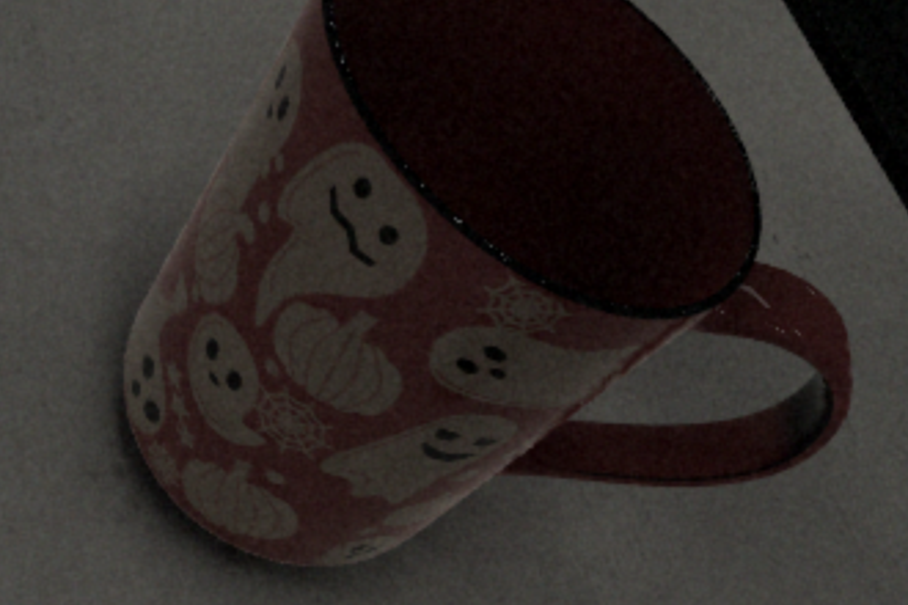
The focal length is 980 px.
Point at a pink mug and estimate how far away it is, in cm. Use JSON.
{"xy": [425, 331], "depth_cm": 15.2}
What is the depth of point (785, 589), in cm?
31.0
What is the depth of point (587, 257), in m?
0.219
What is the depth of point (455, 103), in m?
0.220
